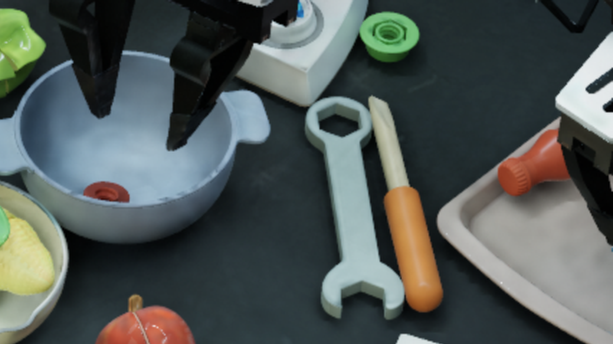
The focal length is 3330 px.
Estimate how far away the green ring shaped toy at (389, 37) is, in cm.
192.8
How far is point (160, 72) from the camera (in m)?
1.842
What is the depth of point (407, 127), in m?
1.886
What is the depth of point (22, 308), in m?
1.776
